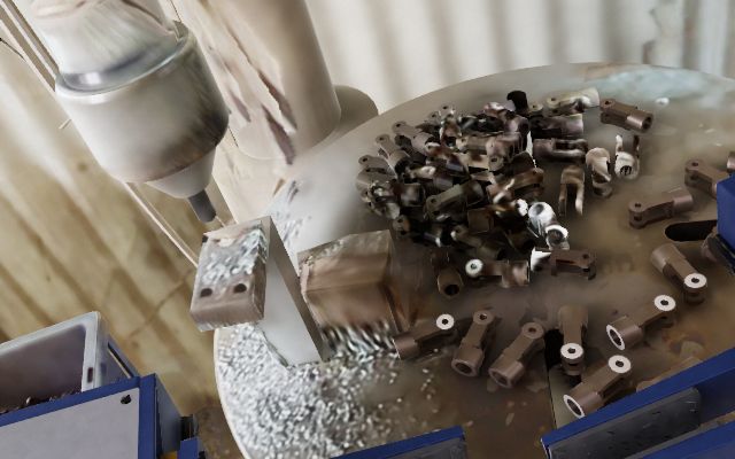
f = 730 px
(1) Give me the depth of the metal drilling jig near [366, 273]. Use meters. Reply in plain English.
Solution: The metal drilling jig near [366, 273] has a depth from the camera of 0.355m.
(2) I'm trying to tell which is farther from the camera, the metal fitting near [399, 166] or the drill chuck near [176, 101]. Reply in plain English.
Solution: Comparing how far the metal fitting near [399, 166] and the drill chuck near [176, 101] are from the camera, the farther is the metal fitting.
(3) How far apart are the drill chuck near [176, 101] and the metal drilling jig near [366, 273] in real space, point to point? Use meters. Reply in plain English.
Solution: As the crow flies, the drill chuck near [176, 101] to the metal drilling jig near [366, 273] is 0.142m.
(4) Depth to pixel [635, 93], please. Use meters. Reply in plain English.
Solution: Pixel [635, 93] lies at roughly 0.487m from the camera.
